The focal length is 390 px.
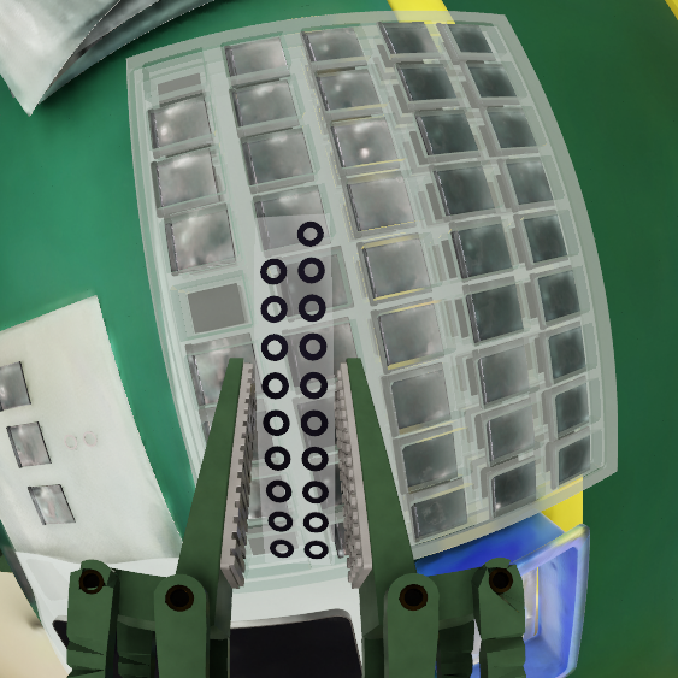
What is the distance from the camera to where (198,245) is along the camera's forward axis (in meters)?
0.15

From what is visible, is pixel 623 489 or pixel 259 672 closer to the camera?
pixel 259 672

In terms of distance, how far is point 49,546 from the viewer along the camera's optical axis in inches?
7.13

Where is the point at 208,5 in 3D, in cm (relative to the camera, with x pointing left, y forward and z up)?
(7.8, 17.9, 21.5)

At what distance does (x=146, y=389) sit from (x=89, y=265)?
75 millimetres

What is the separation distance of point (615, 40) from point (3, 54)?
1.595 ft

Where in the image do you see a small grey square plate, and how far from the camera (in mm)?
(5,381), 171 mm

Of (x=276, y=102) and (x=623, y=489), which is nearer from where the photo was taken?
(x=276, y=102)

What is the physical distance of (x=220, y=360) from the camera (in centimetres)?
15.5

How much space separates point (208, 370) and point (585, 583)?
24.2 cm

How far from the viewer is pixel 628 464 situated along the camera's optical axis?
0.771 feet

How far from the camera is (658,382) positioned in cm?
23.5

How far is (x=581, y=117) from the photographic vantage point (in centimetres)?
21.9

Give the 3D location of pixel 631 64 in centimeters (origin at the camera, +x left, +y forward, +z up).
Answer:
(-27.8, 22.6, 23.5)

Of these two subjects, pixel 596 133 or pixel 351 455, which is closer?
pixel 351 455

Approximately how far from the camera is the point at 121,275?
7.21 inches

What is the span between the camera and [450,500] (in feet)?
0.56

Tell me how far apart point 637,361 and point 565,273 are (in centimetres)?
13.1
